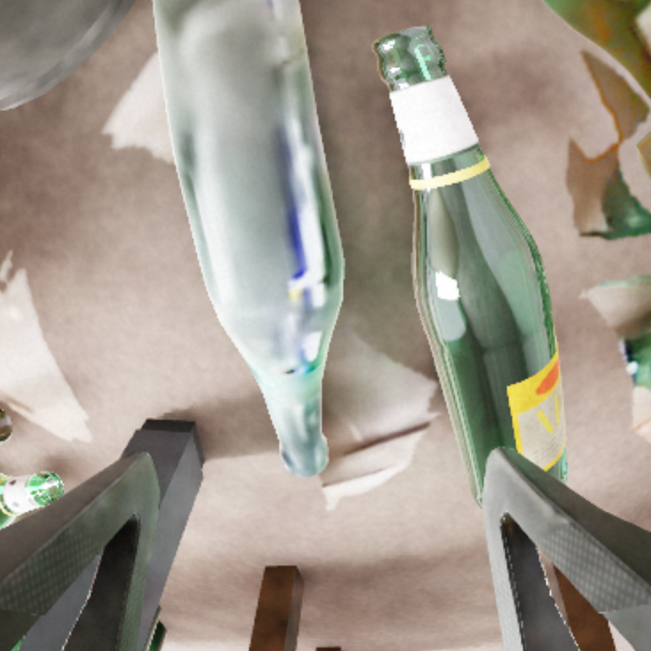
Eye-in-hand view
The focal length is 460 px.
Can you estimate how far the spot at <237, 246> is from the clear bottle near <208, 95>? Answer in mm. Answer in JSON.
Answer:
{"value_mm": 62}
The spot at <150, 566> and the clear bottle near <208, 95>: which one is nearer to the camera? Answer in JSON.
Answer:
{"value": "clear bottle near <208, 95>"}
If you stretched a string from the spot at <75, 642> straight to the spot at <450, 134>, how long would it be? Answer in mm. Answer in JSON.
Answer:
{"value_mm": 202}
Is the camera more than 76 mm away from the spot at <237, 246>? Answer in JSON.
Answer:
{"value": true}
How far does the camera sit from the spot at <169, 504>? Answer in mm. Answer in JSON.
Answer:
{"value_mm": 249}
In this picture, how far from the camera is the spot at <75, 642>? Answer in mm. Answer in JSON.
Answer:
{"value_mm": 68}
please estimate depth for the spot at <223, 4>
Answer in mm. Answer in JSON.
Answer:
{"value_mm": 138}
